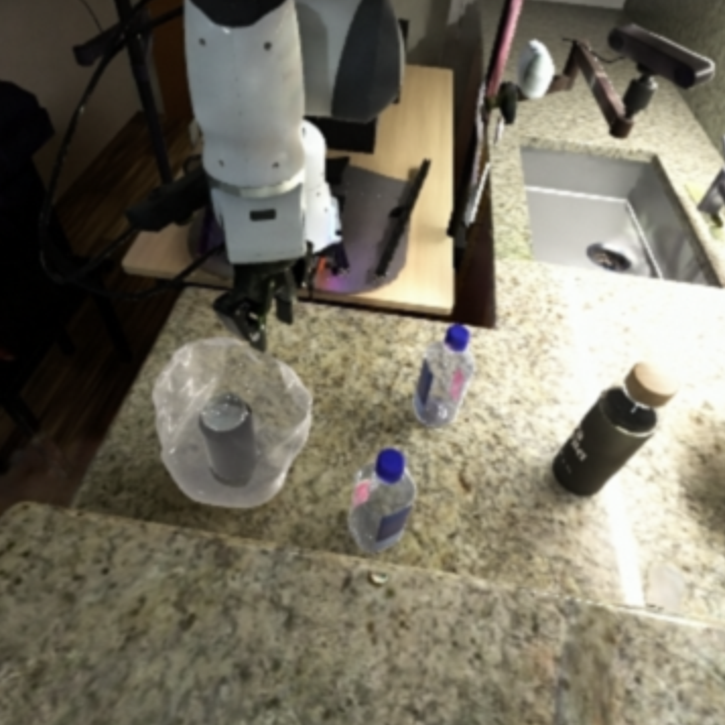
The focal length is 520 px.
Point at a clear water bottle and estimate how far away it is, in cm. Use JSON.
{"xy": [449, 370], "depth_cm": 67.7}
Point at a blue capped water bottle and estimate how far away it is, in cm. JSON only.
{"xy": [384, 526], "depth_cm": 58.0}
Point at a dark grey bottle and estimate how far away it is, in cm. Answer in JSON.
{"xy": [583, 464], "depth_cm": 66.6}
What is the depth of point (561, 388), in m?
0.841
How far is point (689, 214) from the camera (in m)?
1.212
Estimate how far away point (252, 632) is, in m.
0.479
